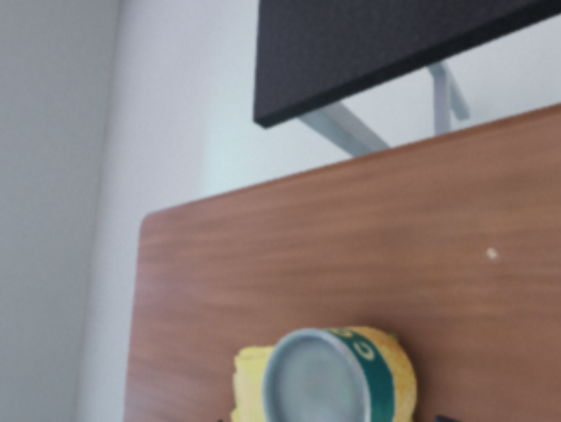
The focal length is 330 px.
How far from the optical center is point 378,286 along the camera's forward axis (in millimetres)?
209

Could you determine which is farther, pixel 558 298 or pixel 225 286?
pixel 225 286

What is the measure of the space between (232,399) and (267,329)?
0.074 metres

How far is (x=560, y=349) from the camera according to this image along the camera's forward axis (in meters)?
0.137

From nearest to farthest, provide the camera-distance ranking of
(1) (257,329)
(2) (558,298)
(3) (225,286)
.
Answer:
(2) (558,298) → (1) (257,329) → (3) (225,286)

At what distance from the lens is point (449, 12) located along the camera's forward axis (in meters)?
0.217

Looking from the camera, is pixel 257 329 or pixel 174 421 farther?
pixel 174 421

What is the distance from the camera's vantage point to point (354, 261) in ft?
0.741

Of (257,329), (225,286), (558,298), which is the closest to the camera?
(558,298)

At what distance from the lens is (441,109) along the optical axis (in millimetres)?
748

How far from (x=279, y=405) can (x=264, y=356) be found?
0.275 ft

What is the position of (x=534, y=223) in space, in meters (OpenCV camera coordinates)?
(0.132, 0.008, 0.159)

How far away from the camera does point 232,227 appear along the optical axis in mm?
326

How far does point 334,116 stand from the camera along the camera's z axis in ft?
1.209

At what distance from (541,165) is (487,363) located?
0.107 meters

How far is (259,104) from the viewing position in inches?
12.95

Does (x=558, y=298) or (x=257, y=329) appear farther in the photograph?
(x=257, y=329)

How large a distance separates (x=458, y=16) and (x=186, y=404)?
0.384 m

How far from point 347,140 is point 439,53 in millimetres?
182

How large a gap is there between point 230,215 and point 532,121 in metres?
0.247

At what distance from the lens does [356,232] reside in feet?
0.757

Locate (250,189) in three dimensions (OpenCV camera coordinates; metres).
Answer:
(-0.023, -0.015, 0.319)

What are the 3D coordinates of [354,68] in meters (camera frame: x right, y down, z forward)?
(0.059, -0.101, 0.260)
